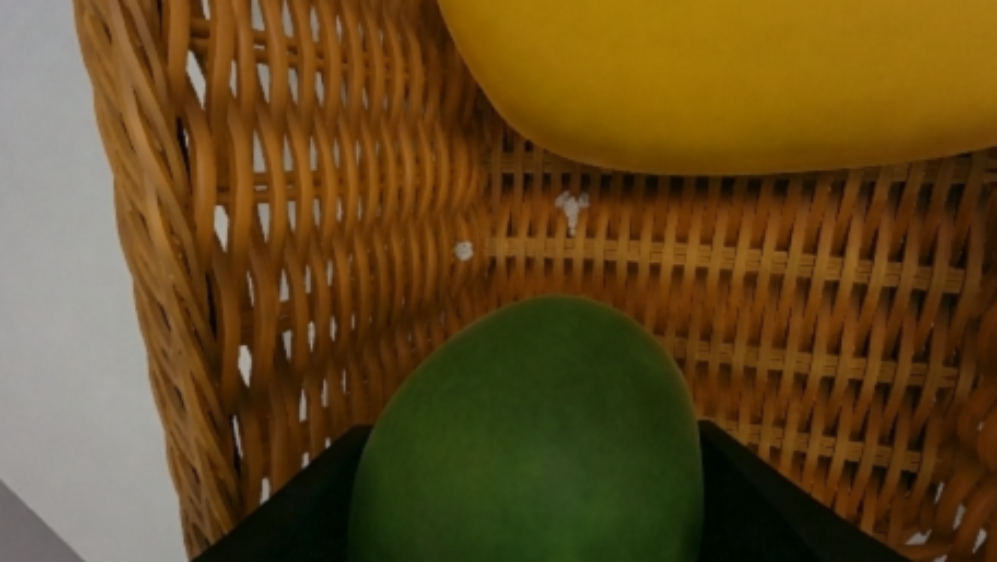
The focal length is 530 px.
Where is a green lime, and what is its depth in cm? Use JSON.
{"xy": [503, 451], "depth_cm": 7.5}
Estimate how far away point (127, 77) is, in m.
0.08
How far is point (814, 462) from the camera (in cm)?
13.6
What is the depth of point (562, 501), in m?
0.07
